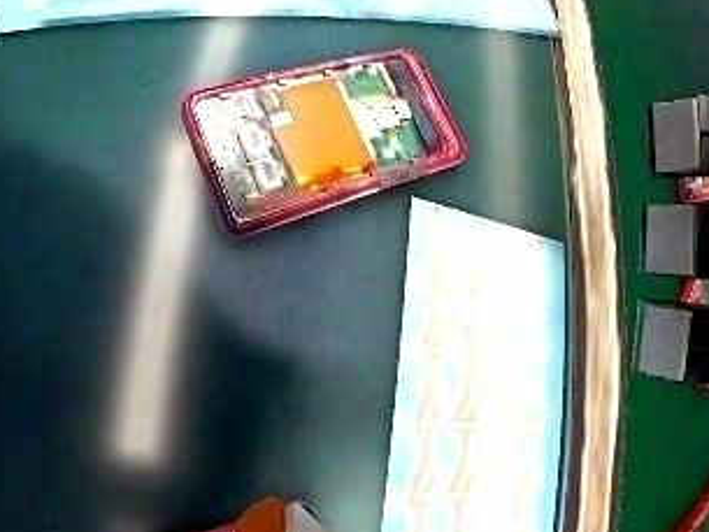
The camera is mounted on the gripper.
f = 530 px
**Please identify which of the pale sticker sheet at (498,342) and the spot at pixel (698,502) is nearest the camera.
(1) the pale sticker sheet at (498,342) (2) the spot at pixel (698,502)**
1

**The spot at pixel (487,521) or the spot at pixel (63,493), which one's closer?
(1) the spot at pixel (63,493) (2) the spot at pixel (487,521)**
1

**In this image, is the spot at pixel (221,433) over 5 inches away from the camera?
(1) Yes (2) No**
1

**What is the true 3D distance from the pale sticker sheet at (498,342) to the spot at pixel (698,502)?
(1) 15.1 inches (2) 8.2 inches (3) 28.0 inches**
2

**How far off is the spot at pixel (387,338) from whoever took this picture?
(1) 16.7 inches (2) 8.7 inches**
2

**What is the Euclidean distance between the spot at pixel (387,338) and the spot at pixel (63,493)?
(1) 9.2 inches (2) 5.6 inches**
2

**Distance of the spot at pixel (238,342) from the lens?
(1) 7.8 inches (2) 17.2 inches (3) 25.6 inches (4) 11.6 inches**
1

